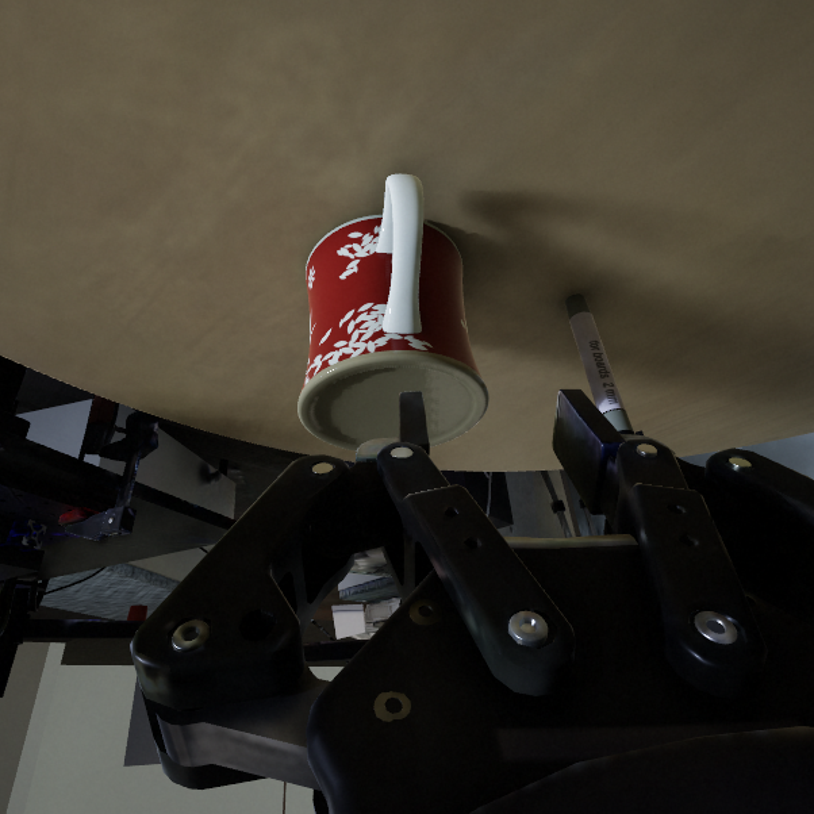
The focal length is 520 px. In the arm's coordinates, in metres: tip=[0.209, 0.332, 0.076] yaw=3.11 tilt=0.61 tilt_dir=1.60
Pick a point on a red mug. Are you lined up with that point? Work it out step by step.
Red mug: at (410, 284)
Going straight down, the gripper lands at: (440, 156)
Gap right in the picture ≈ -0.018 m
Gap up in the picture ≈ -0.017 m
Picture right, in the arm's axes = (cos(yaw), sin(yaw)) = (cos(3.11), sin(3.11)) = (-1.000, 0.032)
Picture up, in the arm's axes = (-sin(yaw), cos(yaw)) = (-0.032, -1.000)
Move = gap right · picture right + gap up · picture up = -0.018 · (-1.000, 0.032) + (-0.017) · (-0.032, -1.000) = (0.019, 0.016) m
Target = tip + move = (0.209, 0.332) + (0.019, 0.016) = (0.228, 0.348) m
Length of the move = √(0.019² + 0.016²) = 0.025 m
Lined up (within 0.02 m)? 0.025 ≥ 0.02, so no
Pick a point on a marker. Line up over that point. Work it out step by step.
Marker: at (598, 358)
Going straight down, the gripper lands at: (440, 156)
Gap right in the picture ≈ 0.093 m
Gap up in the picture ≈ -0.099 m
Picture right, in the arm's axes = (cos(yaw), sin(yaw)) = (cos(3.11), sin(3.11)) = (-1.000, 0.032)
Picture up, in the arm's axes = (-sin(yaw), cos(yaw)) = (-0.032, -1.000)
Move = gap right · picture right + gap up · picture up = 0.093 · (-1.000, 0.032) + (-0.099) · (-0.032, -1.000) = (-0.090, 0.102) m
Target = tip + move = (0.209, 0.332) + (-0.090, 0.102) = (0.119, 0.434) m
Length of the move = √((-0.090)² + 0.102²) = 0.136 m
Lined up already (within 0.02 m)? 0.136 ≥ 0.02, so no
